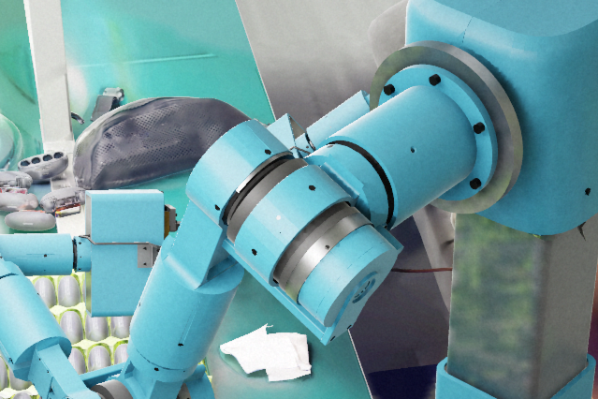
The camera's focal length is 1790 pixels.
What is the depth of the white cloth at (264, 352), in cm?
220.1
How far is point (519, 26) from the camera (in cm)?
168.8
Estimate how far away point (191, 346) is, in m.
1.731
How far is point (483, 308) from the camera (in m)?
1.981
